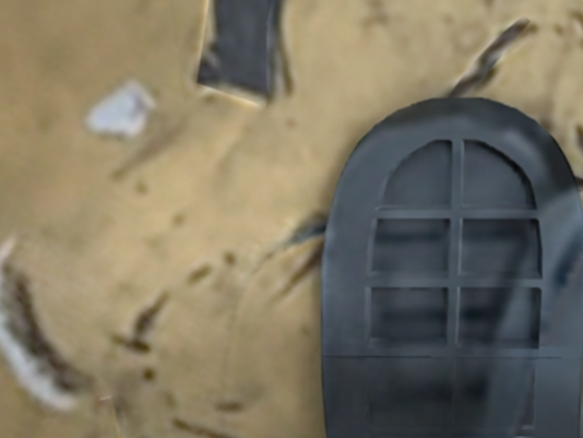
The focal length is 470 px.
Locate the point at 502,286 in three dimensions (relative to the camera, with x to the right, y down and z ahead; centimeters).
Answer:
(5.6, 1.8, 11.6)

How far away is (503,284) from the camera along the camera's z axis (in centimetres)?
11.6

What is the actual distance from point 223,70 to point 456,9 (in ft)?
0.239

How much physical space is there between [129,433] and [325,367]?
0.224 feet

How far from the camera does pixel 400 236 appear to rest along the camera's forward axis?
129 millimetres

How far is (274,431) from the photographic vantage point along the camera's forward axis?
161 millimetres

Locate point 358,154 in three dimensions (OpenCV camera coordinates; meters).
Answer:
(0.019, -0.018, 0.125)

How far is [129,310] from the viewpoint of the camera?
0.548 feet

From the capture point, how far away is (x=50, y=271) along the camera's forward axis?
171mm

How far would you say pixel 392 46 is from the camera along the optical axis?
0.441ft

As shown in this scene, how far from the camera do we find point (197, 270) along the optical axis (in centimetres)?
16.0

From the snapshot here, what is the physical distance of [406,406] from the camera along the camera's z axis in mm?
131

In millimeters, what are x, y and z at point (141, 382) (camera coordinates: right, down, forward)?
(-38, 46, 169)

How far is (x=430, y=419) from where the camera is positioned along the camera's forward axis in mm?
129
